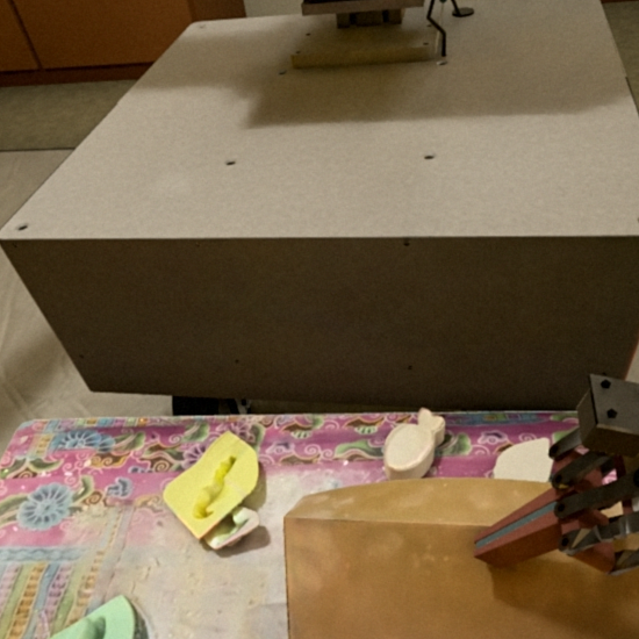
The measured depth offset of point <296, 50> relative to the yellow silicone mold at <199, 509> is 27 centimeters.
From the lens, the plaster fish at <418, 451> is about 50 centimeters away.
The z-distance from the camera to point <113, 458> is 58 centimeters.
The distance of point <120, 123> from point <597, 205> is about 51 centimeters.
